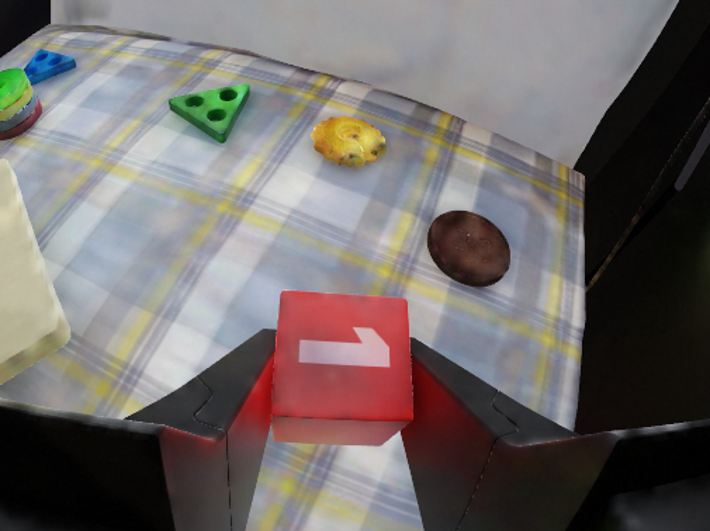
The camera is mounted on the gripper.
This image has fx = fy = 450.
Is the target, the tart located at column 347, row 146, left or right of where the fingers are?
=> right
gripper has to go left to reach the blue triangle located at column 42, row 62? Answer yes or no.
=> yes
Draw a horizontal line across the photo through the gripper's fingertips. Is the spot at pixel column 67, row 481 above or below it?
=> below
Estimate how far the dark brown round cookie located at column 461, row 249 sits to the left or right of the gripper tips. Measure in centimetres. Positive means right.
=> 7.2
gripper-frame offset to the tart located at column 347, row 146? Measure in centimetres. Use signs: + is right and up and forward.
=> [1.7, 4.0, 15.6]
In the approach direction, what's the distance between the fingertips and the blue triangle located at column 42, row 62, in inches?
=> 9.4
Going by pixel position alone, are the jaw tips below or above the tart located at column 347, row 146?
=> below
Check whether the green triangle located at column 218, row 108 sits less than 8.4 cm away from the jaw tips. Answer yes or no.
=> no
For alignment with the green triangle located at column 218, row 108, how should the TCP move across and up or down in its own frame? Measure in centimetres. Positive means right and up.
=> [-6.0, 6.3]
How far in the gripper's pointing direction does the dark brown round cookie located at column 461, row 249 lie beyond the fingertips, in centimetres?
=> 11.0
